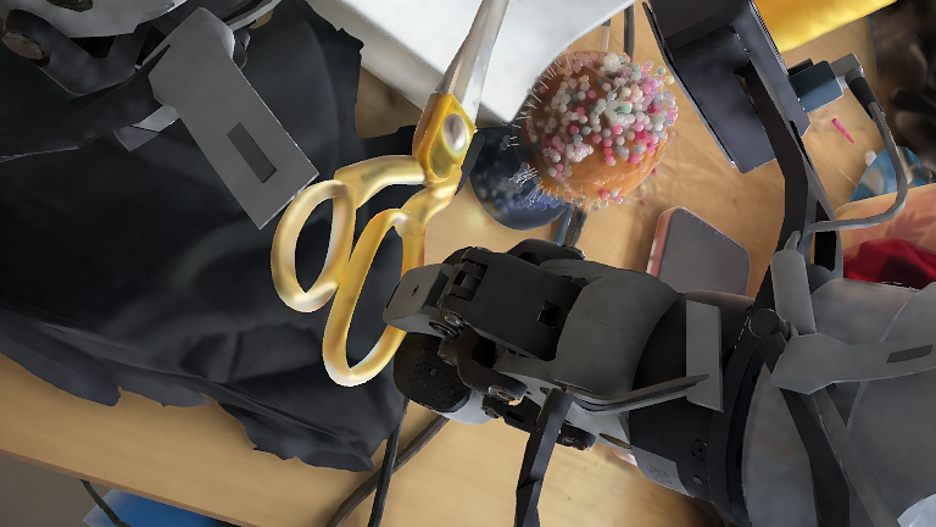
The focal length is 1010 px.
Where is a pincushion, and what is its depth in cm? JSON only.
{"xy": [566, 128], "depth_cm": 49.9}
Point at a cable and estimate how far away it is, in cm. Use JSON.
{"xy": [436, 425], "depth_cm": 51.8}
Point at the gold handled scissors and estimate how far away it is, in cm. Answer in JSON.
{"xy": [434, 160], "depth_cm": 37.5}
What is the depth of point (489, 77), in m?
0.493
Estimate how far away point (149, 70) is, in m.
0.140
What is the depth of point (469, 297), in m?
0.291
